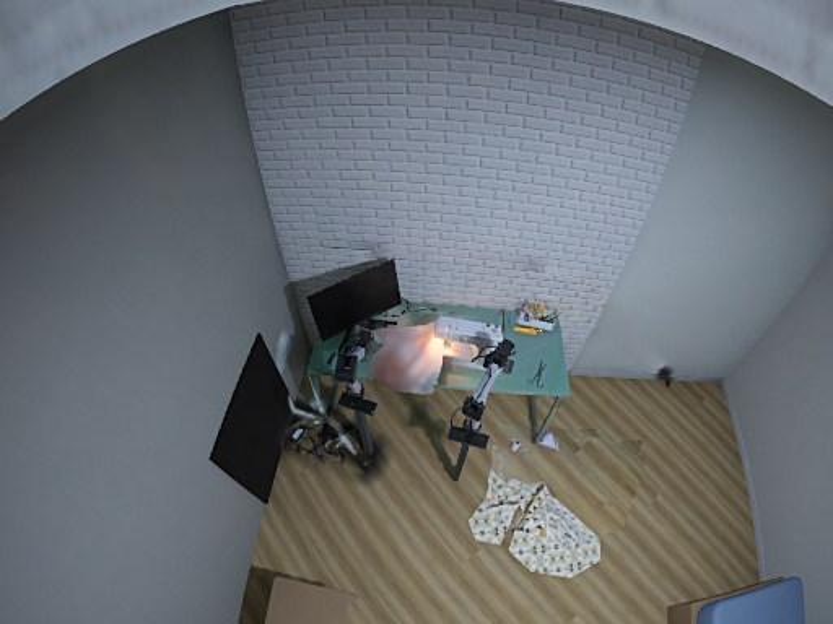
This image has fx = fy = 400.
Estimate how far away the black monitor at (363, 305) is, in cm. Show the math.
Physical size: about 54.3 cm
Opposite edges: (317, 327), (399, 290)
Size in the image = sqrt((399 - 317)^2 + (327 - 290)^2) = 90 px
Distance from the camera = focal length * physical size / size in the image = 400 * 54.3 / 90 = 241.3 cm
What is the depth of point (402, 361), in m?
2.26
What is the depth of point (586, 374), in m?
3.06
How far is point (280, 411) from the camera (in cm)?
260.7
